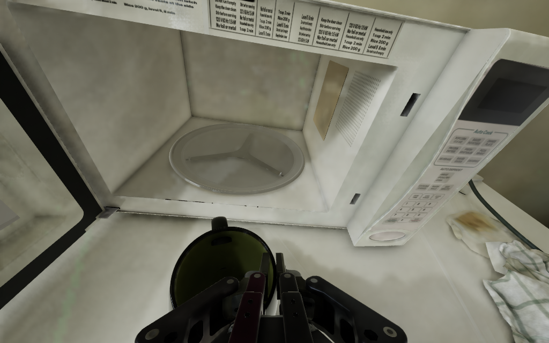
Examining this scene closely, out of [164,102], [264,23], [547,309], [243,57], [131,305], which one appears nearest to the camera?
[264,23]

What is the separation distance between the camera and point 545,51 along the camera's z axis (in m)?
0.140

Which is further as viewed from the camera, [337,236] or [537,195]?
[537,195]

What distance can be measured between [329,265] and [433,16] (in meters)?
0.759

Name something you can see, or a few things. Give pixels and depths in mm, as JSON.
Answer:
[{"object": "cable", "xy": [512, 229], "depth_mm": 386}, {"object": "glass turntable", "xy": [224, 156], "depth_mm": 396}]

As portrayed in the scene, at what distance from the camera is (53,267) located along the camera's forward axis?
0.767 feet

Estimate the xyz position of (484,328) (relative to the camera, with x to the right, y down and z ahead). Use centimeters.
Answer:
(28.9, 21.6, 24.6)

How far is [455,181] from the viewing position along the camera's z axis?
225 millimetres

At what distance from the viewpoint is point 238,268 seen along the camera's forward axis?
242 mm

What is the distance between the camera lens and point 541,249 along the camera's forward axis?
38.0 cm

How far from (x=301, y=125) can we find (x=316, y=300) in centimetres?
50.7

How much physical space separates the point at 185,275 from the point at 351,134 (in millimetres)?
271

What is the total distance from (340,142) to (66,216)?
0.389 metres

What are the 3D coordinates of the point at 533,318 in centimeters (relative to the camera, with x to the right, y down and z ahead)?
(35.2, 20.0, 24.3)

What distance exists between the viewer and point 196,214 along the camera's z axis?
0.304 m

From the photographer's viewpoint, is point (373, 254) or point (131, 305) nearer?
point (131, 305)

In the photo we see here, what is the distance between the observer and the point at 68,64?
0.196 metres

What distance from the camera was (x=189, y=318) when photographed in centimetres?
9.5
